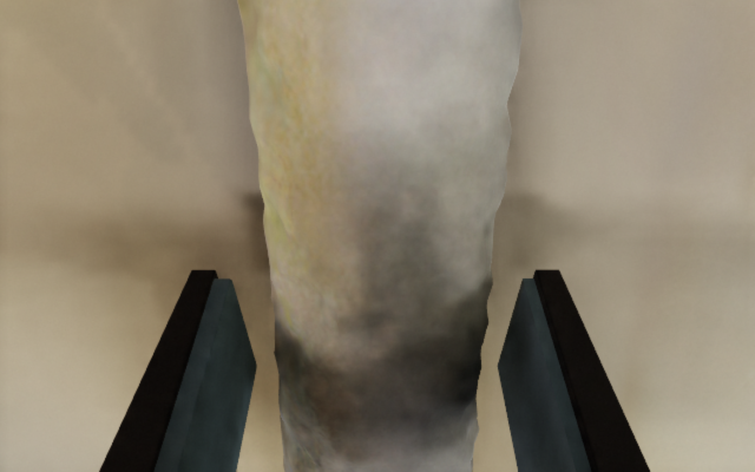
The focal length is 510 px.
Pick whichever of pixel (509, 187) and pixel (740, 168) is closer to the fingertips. pixel (509, 187)
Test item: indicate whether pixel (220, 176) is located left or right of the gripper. left
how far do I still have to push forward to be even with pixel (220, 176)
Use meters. 0.030 m
